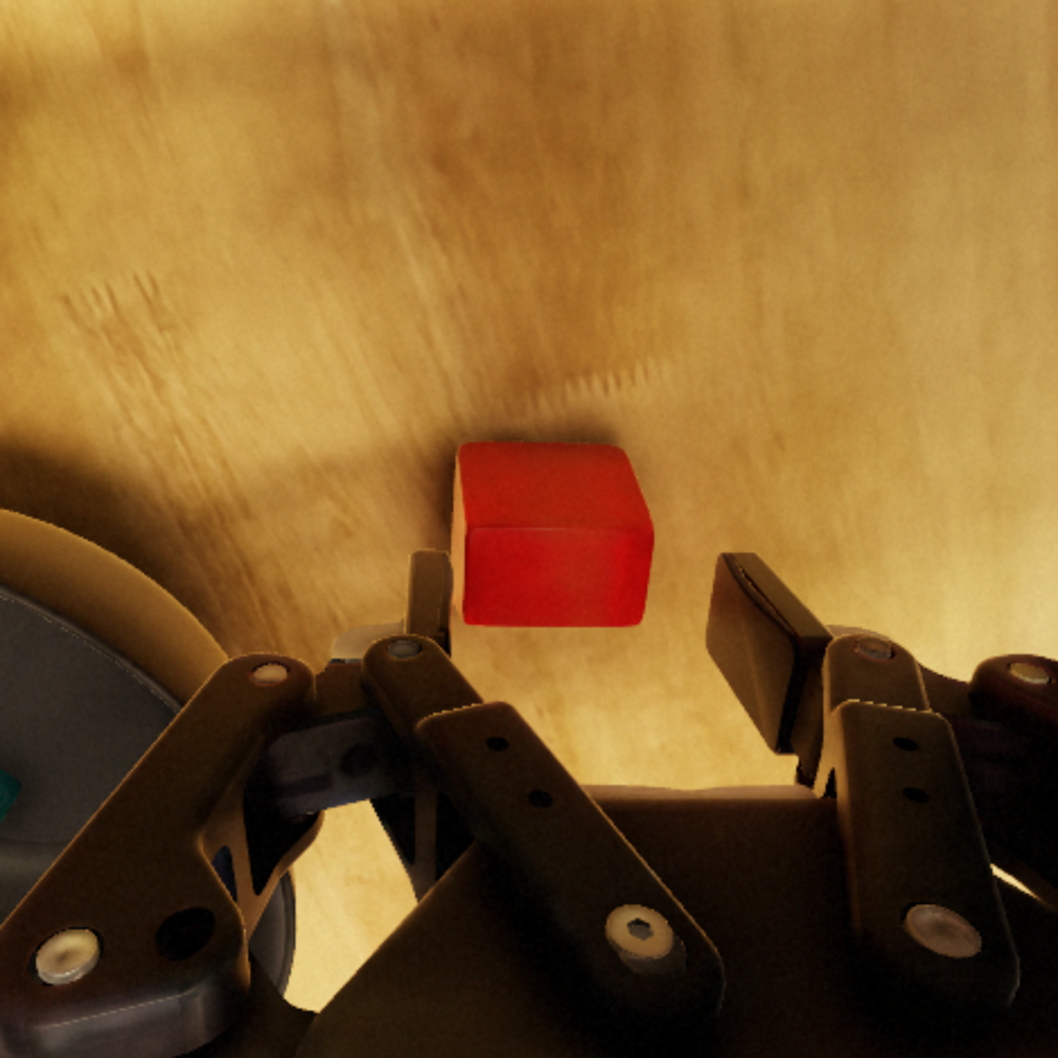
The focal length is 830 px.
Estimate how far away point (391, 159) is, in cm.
17.0
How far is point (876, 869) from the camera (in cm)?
7.5
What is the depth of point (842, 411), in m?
0.194
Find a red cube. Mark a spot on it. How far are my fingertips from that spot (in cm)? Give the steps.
Where the fingertips would meet: pixel (578, 588), depth ≈ 16.7 cm
Red cube: pixel (567, 531), depth ≈ 17.1 cm
Forward = object depth - fingertip depth = 17.1 - 16.7 = 0.4 cm
Right of the fingertips ≈ -0.1 cm
Down from the fingertips ≈ -1.2 cm
Distance = sqrt(forward^2 + right^2 + down^2) = sqrt(0.4^2 + (-0.1)^2 + (-1.2)^2) = 1.3 cm
